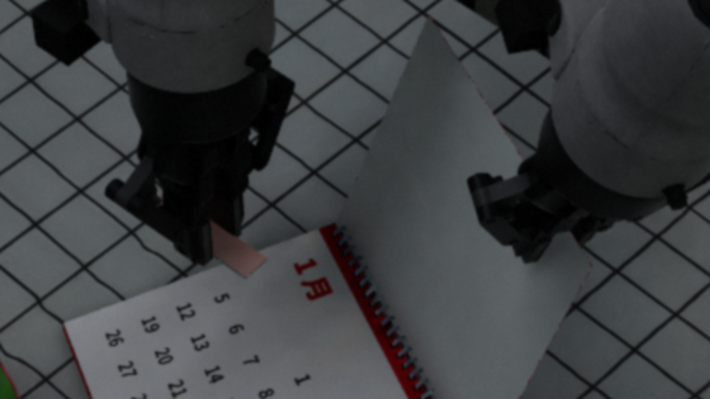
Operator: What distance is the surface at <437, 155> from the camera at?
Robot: The depth is 1.53 meters.
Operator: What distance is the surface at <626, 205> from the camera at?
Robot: The depth is 1.30 meters.
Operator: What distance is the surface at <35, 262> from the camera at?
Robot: The depth is 1.64 meters.
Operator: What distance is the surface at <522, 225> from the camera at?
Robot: The depth is 1.39 meters.
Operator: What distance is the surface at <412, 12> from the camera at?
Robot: The depth is 1.77 meters.
